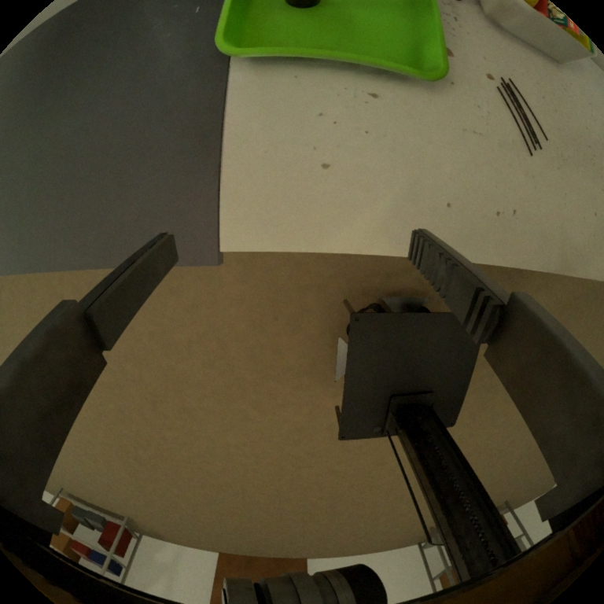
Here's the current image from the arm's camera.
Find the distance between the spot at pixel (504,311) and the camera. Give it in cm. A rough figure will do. About 5 centimeters.
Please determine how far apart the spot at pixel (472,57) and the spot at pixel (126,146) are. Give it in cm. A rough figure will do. About 52 centimeters.
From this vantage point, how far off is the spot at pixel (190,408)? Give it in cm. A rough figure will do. About 124 centimeters.
